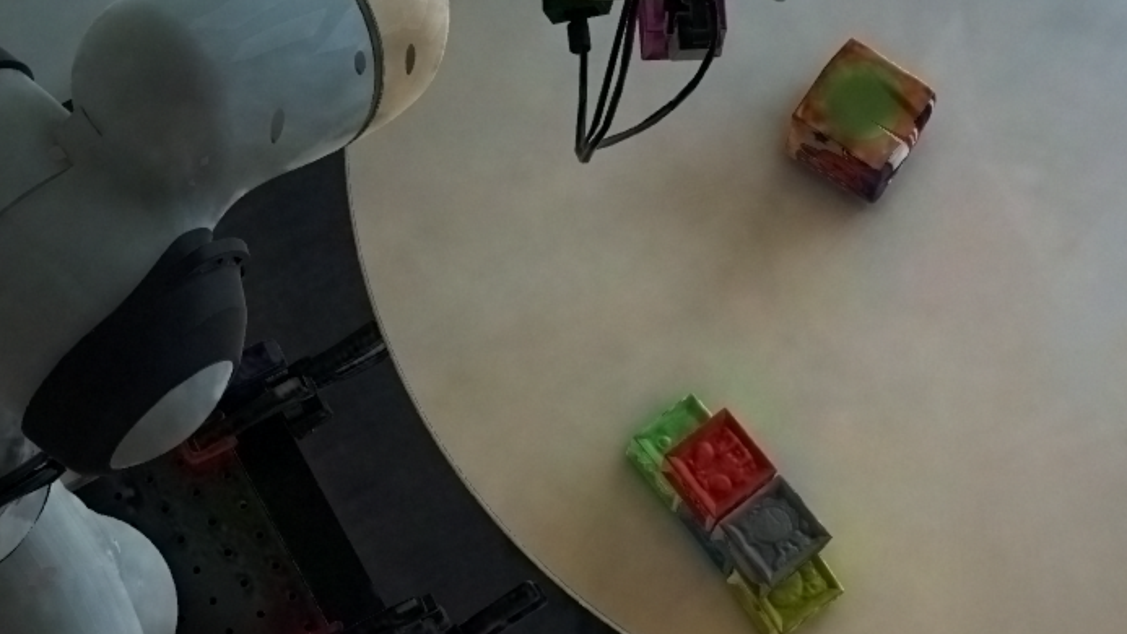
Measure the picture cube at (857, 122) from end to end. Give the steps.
Physical size ≈ 10.1 cm
Edges: (823, 176), (895, 65)
Apparent size = sqrt((895 - 823)^2 + (176 - 65)^2) = 132 px
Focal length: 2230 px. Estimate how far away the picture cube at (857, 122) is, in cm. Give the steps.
Distance = focal length * physical size / apparent size = 2230 * 10.1 / 132 = 170.6 cm
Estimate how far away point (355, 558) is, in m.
1.627
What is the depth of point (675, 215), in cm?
165.4
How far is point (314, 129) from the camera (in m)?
0.979
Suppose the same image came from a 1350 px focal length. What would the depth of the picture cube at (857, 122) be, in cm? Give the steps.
Distance = focal length * physical size / apparent size = 1350 * 10.1 / 132 = 103.3 cm
